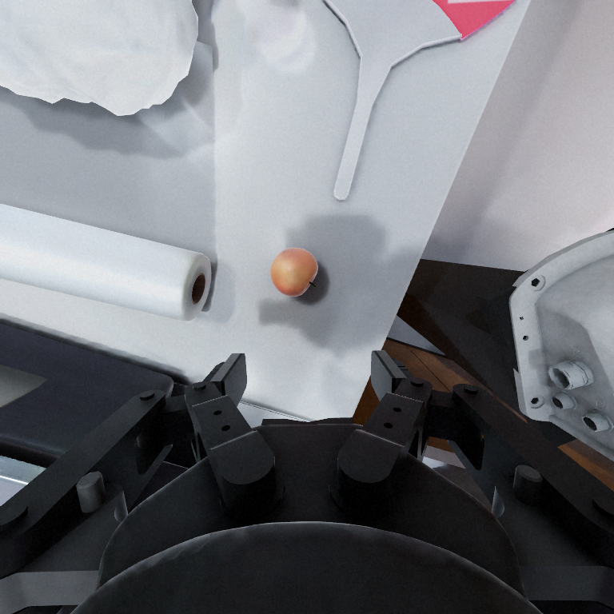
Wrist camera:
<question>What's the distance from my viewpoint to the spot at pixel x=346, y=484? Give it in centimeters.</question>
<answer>5.5 centimeters</answer>
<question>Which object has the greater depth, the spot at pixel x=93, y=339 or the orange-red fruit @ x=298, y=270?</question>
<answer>the spot at pixel x=93, y=339</answer>
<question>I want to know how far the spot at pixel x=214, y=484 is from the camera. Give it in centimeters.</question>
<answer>6.3 centimeters</answer>
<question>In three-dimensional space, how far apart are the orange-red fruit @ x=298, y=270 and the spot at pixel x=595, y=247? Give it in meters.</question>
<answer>0.280 meters</answer>
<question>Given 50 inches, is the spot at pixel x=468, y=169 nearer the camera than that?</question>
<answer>yes</answer>
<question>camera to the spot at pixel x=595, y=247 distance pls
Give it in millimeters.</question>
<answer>241 millimeters</answer>
